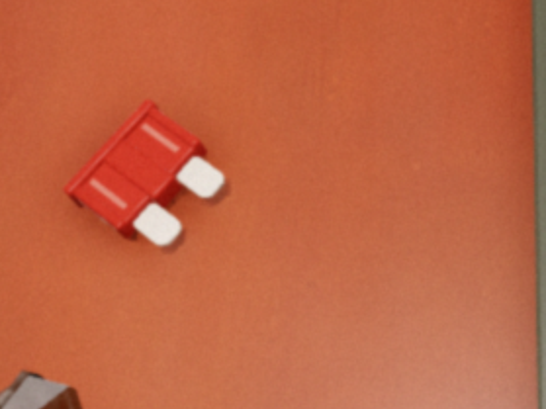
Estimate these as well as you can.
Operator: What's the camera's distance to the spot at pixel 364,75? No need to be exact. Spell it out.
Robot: Twenty-three centimetres
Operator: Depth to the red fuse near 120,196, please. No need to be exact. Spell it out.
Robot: Twenty-three centimetres
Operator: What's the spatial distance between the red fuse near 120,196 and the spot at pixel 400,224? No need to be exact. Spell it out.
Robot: Four centimetres
